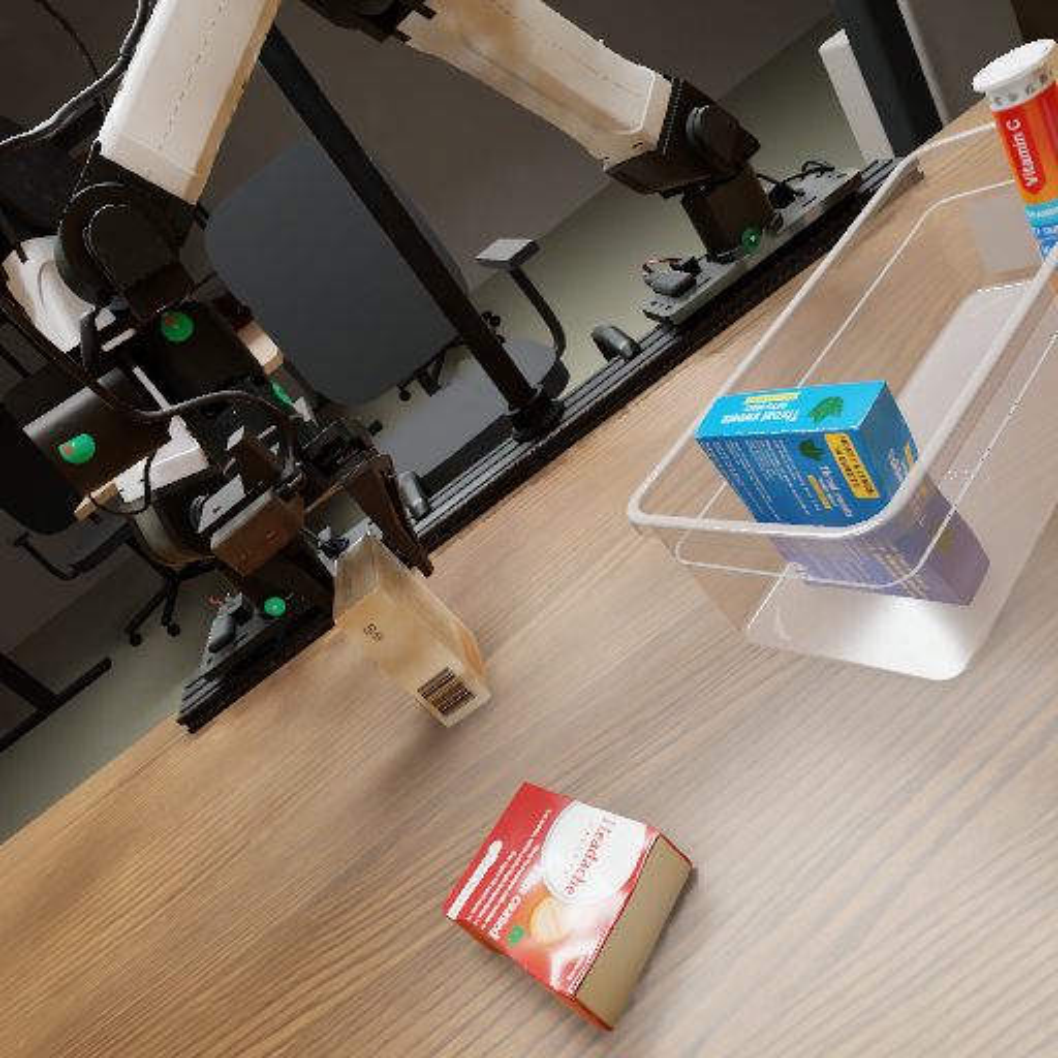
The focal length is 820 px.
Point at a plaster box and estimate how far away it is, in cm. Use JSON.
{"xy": [377, 608], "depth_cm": 46.5}
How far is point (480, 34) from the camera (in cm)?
53.8
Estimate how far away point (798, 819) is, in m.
0.33
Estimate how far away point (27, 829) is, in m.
0.79
